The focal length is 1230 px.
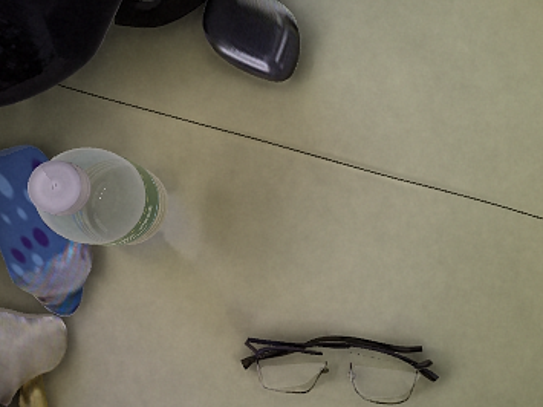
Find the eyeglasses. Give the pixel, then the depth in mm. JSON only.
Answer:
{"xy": [386, 378], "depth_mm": 892}

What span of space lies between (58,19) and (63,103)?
0.109 metres

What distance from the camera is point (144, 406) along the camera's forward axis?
924 millimetres

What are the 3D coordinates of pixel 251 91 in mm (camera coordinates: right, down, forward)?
(-15, -85, 931)

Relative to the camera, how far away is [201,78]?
93.4 cm

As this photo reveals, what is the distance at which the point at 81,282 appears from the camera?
921 millimetres

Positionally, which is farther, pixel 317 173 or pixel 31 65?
pixel 317 173

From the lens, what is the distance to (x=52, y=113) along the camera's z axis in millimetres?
942

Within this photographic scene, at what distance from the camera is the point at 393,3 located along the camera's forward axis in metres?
0.925

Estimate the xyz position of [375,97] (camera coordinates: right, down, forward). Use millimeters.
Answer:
(78, -80, 923)

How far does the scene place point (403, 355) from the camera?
911 millimetres

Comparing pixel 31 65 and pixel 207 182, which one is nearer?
pixel 31 65

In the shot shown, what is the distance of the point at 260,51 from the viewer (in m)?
0.909

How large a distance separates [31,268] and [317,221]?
21.5 centimetres

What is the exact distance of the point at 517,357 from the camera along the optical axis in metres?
0.904

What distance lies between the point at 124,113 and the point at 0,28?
0.142 m

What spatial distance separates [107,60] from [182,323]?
20.8cm
